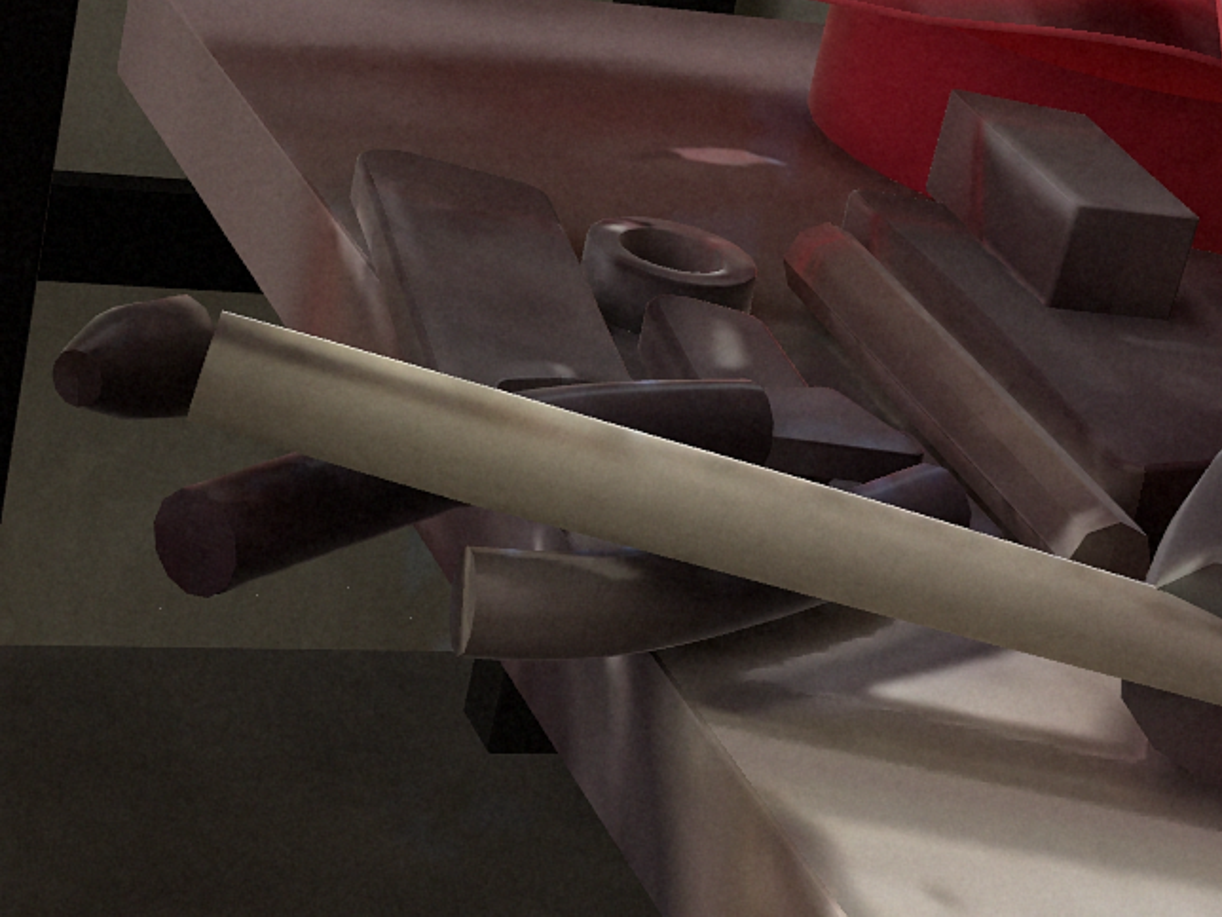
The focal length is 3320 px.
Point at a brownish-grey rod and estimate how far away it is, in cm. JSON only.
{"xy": [919, 382], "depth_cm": 42.1}
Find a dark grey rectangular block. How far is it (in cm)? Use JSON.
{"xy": [1086, 217], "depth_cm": 43.4}
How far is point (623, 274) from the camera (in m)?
0.438
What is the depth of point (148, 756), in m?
1.372
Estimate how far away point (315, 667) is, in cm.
147.5
